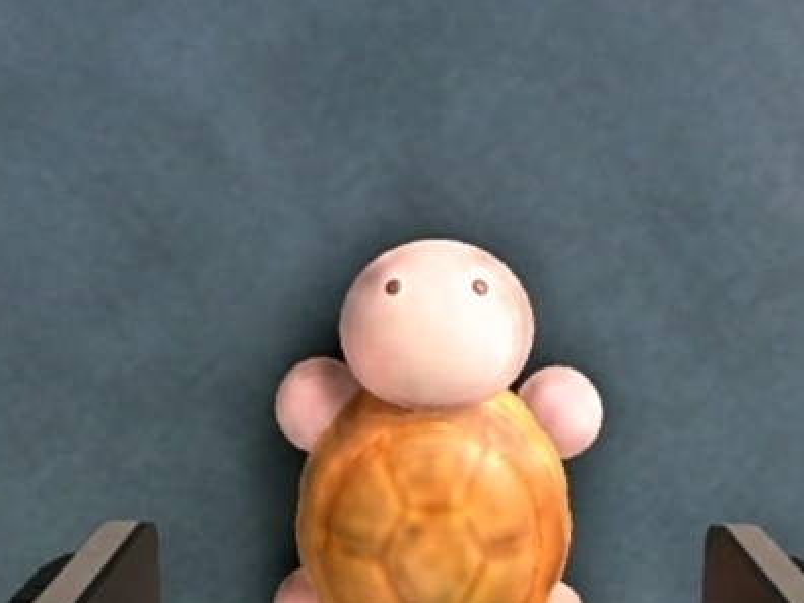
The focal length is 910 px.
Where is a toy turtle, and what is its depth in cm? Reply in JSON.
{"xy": [443, 502], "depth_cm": 14.6}
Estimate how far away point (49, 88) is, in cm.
16.3
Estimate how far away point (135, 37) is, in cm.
16.2
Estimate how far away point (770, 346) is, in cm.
17.0
